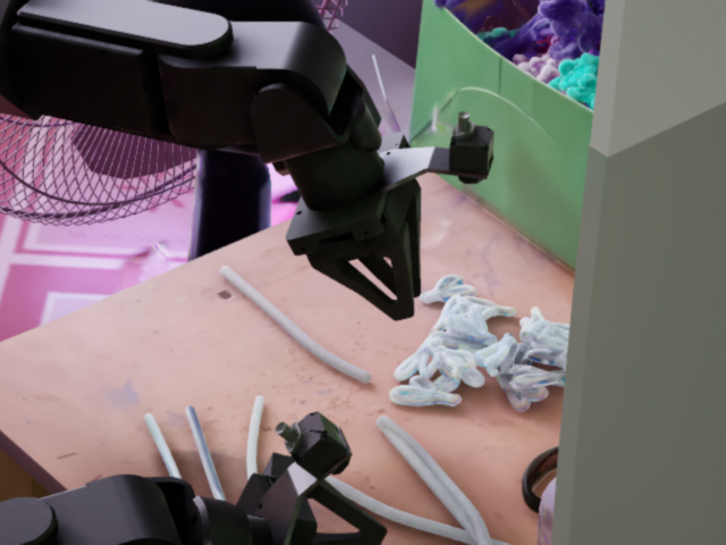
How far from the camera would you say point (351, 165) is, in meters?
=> 2.11
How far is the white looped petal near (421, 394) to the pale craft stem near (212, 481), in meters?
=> 0.17
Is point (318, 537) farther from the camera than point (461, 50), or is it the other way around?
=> point (461, 50)
